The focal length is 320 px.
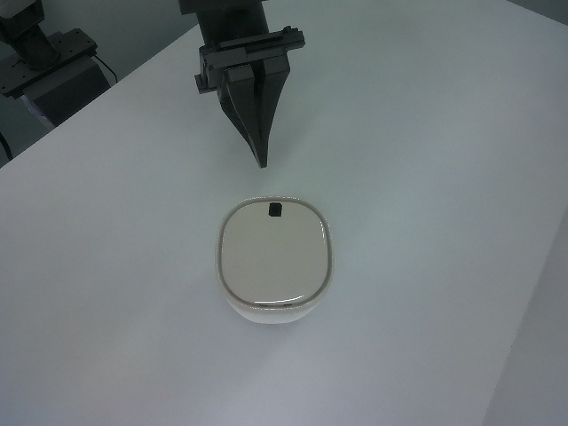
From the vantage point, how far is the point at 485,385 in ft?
1.385

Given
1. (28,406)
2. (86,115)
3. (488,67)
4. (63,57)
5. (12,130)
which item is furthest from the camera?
(12,130)

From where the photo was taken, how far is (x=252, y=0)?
8.15 inches

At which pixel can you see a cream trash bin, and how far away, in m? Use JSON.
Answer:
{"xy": [264, 236], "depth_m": 0.348}

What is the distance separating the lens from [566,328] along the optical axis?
459 millimetres

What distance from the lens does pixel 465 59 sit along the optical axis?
0.691 metres

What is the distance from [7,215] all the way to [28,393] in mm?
268

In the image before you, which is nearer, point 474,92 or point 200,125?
point 200,125

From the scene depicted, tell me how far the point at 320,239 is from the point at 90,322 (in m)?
0.339

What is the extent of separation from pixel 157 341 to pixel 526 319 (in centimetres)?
52.2

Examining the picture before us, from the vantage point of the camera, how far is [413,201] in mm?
537

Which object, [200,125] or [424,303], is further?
[200,125]

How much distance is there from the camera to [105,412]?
0.393 metres

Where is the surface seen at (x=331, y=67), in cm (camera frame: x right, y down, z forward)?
(9.9, -30.4, 66.5)

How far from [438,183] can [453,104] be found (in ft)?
0.640

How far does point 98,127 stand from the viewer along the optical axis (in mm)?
576

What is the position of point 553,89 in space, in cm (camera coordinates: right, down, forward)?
(55.8, -25.7, 66.2)

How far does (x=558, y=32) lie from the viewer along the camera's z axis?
0.742m
